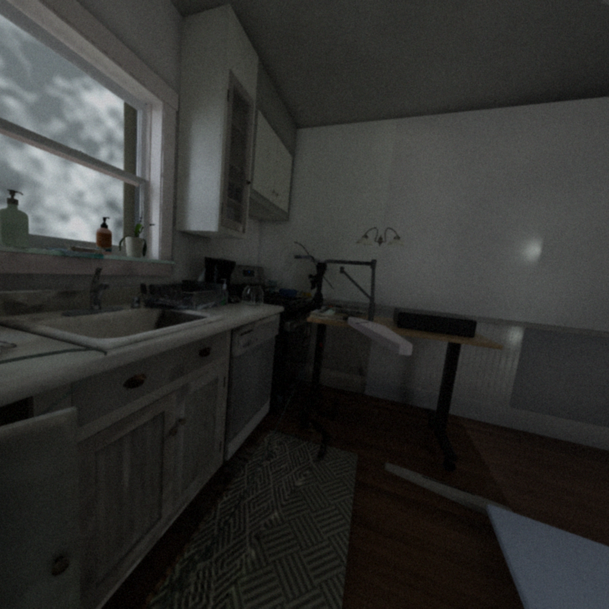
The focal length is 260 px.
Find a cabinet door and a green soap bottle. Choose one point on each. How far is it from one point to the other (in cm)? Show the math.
Cabinet door: pixel (239, 194), depth ≈ 177.1 cm
Green soap bottle: pixel (16, 231), depth ≈ 93.1 cm
Gap across the image ≈ 82.2 cm
Depth gap = 177.1 - 93.1 = 84.0 cm
Distance = sqrt(gap across the image^2 + depth gap^2) = sqrt(82.2^2 + 84.0^2) = 117.5 cm
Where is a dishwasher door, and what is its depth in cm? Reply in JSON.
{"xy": [253, 346], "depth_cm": 153.1}
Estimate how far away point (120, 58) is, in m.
1.213
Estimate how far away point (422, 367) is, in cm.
243.3
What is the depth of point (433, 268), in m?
2.325
